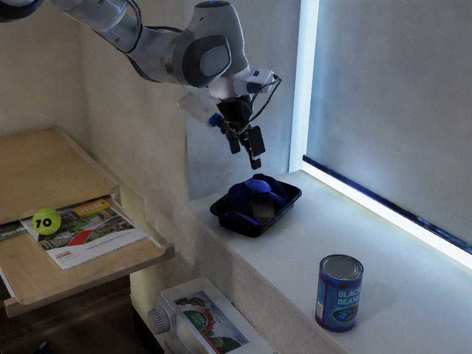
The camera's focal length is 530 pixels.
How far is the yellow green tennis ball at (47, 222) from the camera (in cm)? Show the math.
Actual size ≈ 6.6 cm
Endpoints: (36, 211), (56, 231)
Apparent size = √((56 - 36)² + (231 - 211)²) = 28 px
Distance from the camera = focal length · actual size / apparent size = 530 · 6.6 / 28 = 124.9 cm
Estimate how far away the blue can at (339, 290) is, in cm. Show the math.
Actual size ≈ 13.4 cm
Endpoints: (335, 332), (343, 254)
Apparent size = √((343 - 335)² + (332 - 254)²) = 78 px
Distance from the camera = focal length · actual size / apparent size = 530 · 13.4 / 78 = 91.1 cm
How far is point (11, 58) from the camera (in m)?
1.712
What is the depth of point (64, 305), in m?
1.515
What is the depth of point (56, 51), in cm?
178.0
